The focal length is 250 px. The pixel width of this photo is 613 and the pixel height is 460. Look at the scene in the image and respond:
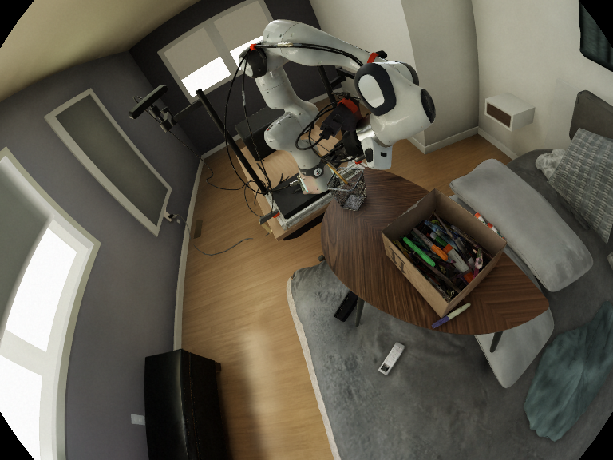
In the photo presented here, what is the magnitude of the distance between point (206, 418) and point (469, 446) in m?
1.435

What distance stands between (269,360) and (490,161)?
5.824ft

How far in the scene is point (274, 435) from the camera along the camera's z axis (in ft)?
3.791

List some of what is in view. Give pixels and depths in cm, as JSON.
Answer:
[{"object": "brown cardboard box", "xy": [452, 210], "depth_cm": 54.8}, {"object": "teal cloth", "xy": [555, 349], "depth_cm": 53.0}, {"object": "grey mesh penholder", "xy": [357, 207], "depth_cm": 77.2}, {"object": "bench", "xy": [184, 394], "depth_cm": 110.2}]

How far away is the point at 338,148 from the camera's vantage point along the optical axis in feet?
1.977

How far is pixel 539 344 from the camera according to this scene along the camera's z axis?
1.807ft

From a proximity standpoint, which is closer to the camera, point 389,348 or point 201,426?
point 389,348

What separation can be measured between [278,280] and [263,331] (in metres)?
0.418

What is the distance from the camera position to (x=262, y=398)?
4.408ft

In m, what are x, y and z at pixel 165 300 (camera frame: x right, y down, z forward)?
(-1.281, 0.642, 1.917)

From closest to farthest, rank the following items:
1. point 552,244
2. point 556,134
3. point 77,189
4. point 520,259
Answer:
point 552,244
point 520,259
point 556,134
point 77,189

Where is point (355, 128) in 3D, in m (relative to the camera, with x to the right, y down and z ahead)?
(0.111, -0.231, 0.518)

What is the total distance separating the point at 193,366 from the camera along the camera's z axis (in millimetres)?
1315

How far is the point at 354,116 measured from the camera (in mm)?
520

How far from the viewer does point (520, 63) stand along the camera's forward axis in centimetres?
105.6

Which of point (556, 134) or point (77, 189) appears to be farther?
point (77, 189)

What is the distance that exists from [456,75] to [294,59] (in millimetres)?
1985

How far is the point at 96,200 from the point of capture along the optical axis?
1485 mm
